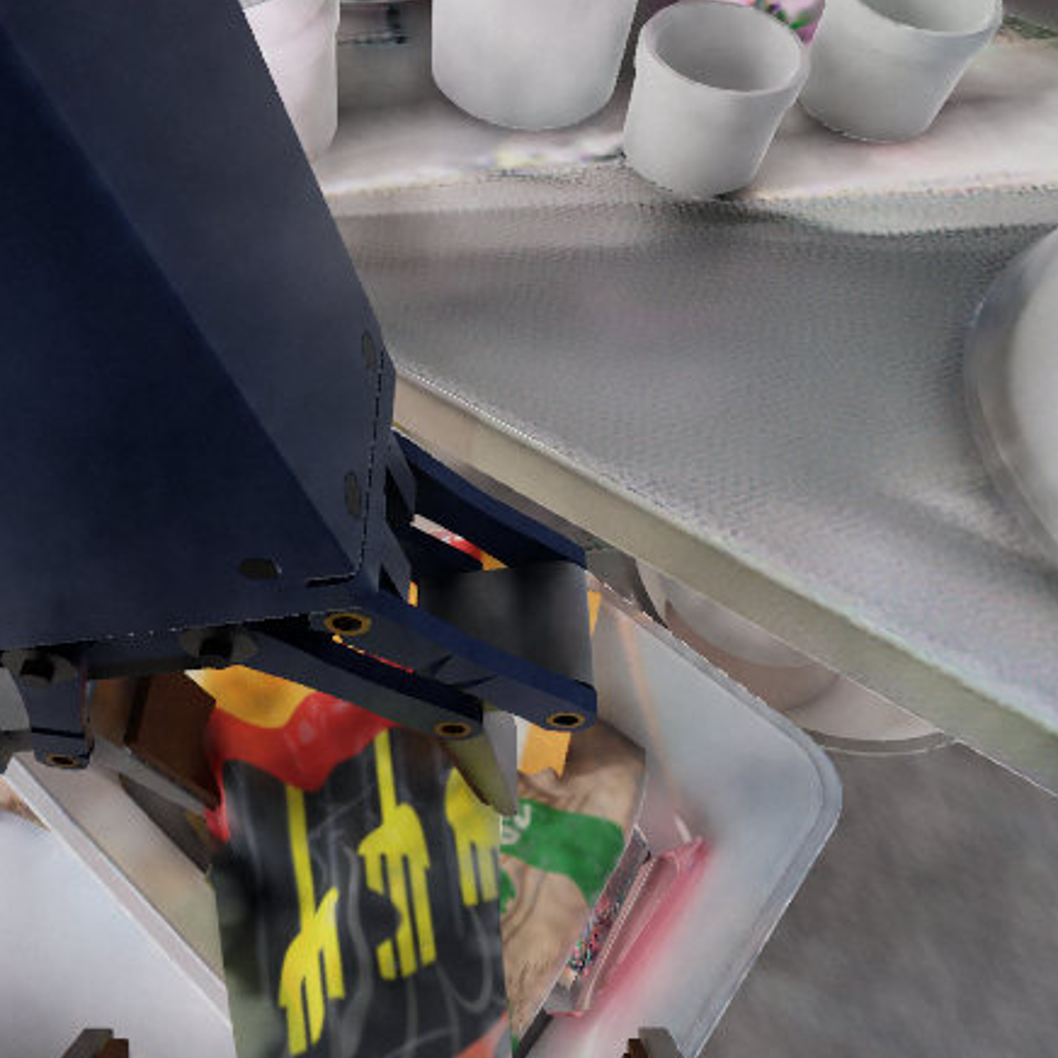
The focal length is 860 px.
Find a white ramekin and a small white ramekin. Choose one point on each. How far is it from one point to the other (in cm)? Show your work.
White ramekin: at (559, 40), depth ≈ 26.4 cm
Small white ramekin: at (721, 103), depth ≈ 24.8 cm
Difference across the image ≈ 5.2 cm
Depth difference = 26.4 − 24.8 = 1.6 cm
Straight-line distance = √(difference across the image² + depth difference²) = √(5.2² + 1.6²) = 5.4 cm
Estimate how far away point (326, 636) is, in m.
0.12
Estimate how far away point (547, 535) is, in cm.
14.5
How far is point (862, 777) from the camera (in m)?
0.51
